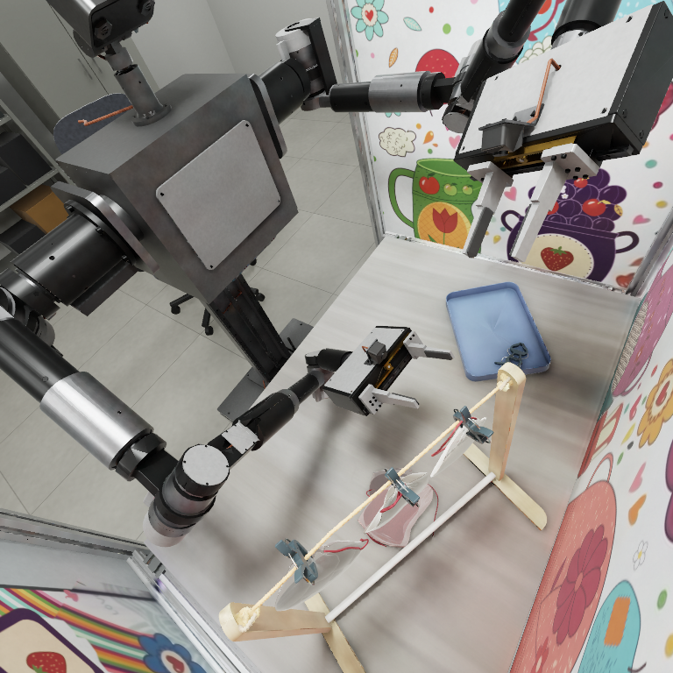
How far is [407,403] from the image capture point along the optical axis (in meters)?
0.499

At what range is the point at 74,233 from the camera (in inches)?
22.39

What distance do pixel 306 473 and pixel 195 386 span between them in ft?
4.581

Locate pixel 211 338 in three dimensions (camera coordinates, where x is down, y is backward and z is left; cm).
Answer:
(1.3, -224.8, 74.6)

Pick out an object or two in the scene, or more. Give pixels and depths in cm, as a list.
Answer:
- white fabric pouch (457,441): 40.8 cm
- blue tray (506,308): 98.6 cm
- wooden clothesline stand (510,386): 41.6 cm
- dark blue-grey clip (294,546): 35.2 cm

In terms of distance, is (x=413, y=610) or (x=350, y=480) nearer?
(x=413, y=610)

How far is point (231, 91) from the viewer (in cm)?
62.6

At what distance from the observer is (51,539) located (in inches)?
28.59

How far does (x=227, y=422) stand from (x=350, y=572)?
128.8 centimetres

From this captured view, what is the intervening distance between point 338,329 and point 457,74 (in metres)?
0.643

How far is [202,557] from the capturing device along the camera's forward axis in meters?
0.805

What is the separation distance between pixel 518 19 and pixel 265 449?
888mm

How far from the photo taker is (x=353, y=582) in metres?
0.713

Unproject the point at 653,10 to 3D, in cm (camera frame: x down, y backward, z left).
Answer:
(-21.7, -25.0, -21.1)

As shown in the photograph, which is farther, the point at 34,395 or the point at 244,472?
the point at 244,472

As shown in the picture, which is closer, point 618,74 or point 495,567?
point 618,74

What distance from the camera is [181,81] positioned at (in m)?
0.701

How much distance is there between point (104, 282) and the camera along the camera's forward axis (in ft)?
2.047
